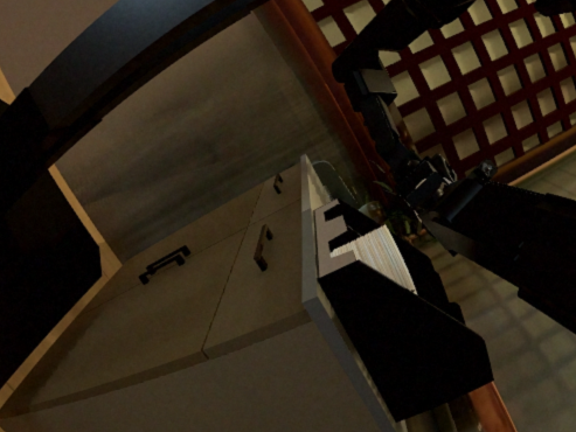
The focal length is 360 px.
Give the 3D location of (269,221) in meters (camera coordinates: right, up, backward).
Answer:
(-0.037, -0.011, -0.716)

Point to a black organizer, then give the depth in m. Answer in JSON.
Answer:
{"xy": [406, 348], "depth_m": 0.398}

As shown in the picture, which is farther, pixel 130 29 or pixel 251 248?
pixel 251 248

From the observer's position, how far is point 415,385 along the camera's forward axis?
16.45 inches

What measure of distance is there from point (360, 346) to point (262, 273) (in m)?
0.176

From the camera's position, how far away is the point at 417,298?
1.233 ft

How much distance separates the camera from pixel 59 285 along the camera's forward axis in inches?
26.59

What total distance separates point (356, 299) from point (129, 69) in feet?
1.279

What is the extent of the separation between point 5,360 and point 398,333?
0.653 m

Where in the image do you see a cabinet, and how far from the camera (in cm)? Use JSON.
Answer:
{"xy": [194, 238], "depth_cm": 94.2}

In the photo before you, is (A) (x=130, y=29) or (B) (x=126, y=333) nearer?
(A) (x=130, y=29)

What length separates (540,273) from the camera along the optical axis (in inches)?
8.49

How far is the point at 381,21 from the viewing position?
2.231 feet

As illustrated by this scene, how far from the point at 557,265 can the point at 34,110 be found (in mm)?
587

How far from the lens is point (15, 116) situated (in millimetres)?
385

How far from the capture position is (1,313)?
0.501 meters

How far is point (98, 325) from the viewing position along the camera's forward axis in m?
0.698

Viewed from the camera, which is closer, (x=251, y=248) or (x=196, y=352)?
(x=196, y=352)

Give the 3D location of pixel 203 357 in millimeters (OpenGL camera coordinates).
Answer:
(-99, -169, -394)
